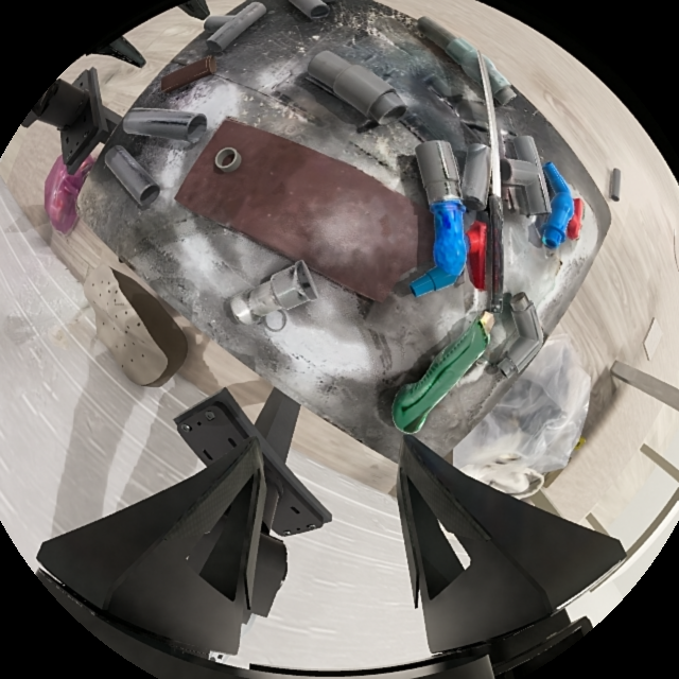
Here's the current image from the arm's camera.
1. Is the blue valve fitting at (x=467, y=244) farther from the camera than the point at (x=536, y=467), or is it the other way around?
The point at (x=536, y=467).
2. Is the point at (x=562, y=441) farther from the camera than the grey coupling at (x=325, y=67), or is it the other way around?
The point at (x=562, y=441).
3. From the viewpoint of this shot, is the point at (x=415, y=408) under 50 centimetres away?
Yes.
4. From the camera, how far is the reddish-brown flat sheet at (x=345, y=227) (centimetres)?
21.0 centimetres.
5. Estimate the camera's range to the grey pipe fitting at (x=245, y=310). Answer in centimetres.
20.1 centimetres.
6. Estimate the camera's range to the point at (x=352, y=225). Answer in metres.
0.210 metres.
